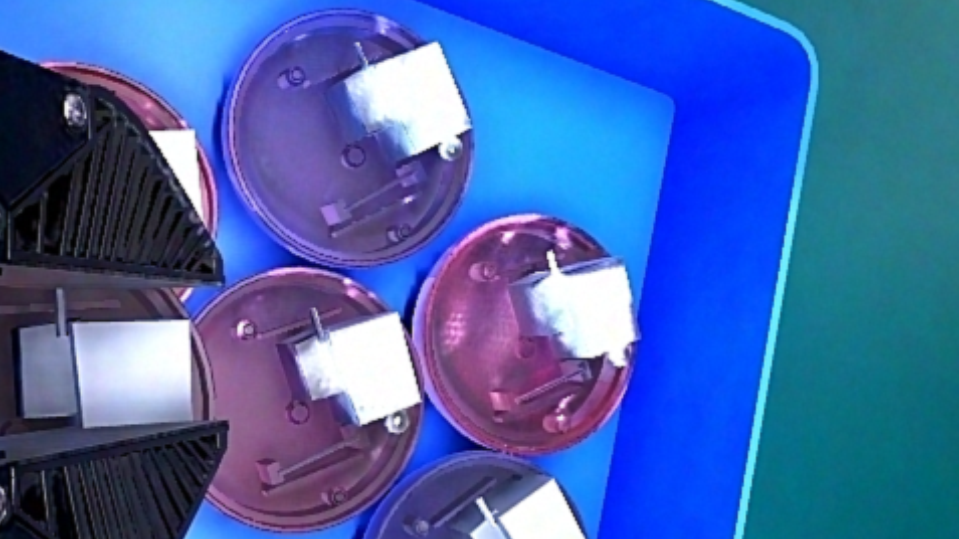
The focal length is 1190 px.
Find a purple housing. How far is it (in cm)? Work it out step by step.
Location: (366, 147)
Opposite edges: (289, 22), (406, 257)
Size in the image = √((406 − 289)² + (257 − 22)²) = 263 px
Physical size ≈ 6.4 cm
Distance = focal length × physical size ÷ size in the image = 1190 × 6.4 ÷ 263 = 29.0 cm
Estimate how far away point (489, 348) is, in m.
0.321
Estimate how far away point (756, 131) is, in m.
0.326
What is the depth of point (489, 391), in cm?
32.1
